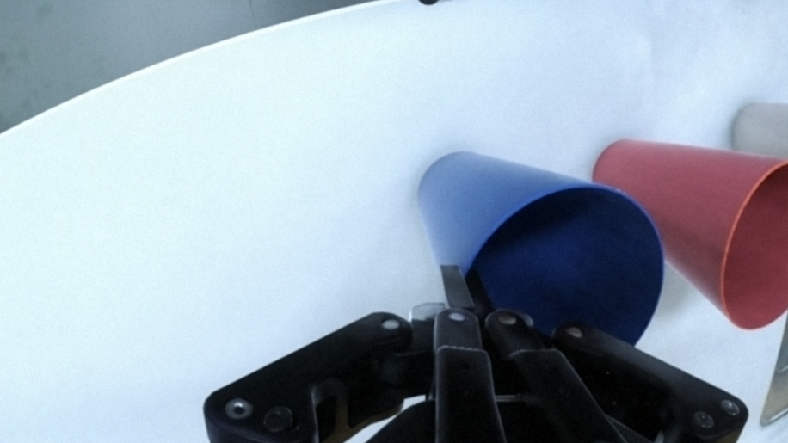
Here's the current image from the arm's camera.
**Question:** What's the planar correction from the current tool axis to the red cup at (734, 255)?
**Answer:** Shift 19.5 cm right and 1.4 cm down.

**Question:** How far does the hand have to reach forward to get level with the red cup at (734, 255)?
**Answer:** 7.2 cm.

